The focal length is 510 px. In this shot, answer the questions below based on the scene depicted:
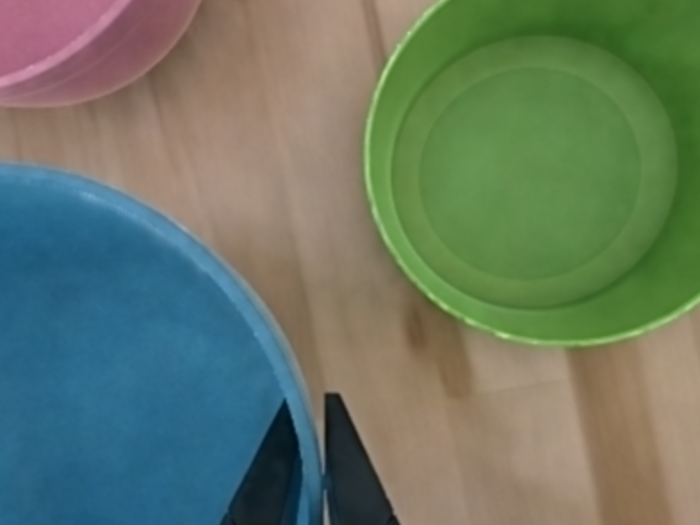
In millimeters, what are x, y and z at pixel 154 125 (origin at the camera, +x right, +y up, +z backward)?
(-86, 58, -216)

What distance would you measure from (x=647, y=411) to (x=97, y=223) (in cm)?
20.4

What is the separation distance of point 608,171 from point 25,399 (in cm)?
22.6

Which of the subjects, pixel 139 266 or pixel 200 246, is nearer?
pixel 200 246

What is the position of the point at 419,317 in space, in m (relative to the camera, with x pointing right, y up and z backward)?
(0.026, -0.023, -0.206)

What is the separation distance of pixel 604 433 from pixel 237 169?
17.8 centimetres

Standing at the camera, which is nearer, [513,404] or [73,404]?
[73,404]

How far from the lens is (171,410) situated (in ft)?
0.565

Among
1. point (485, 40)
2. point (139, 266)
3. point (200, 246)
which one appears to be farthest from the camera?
point (485, 40)

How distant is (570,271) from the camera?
19.8 cm

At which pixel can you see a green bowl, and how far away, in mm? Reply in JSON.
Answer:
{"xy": [496, 184], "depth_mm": 201}

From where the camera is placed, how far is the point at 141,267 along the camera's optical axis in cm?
16.0

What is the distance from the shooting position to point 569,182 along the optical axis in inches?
7.83

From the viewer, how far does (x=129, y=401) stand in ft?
0.569

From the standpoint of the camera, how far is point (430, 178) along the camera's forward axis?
0.667 ft

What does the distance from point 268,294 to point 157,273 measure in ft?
0.192

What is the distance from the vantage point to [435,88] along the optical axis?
20.0 centimetres

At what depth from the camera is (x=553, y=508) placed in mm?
201
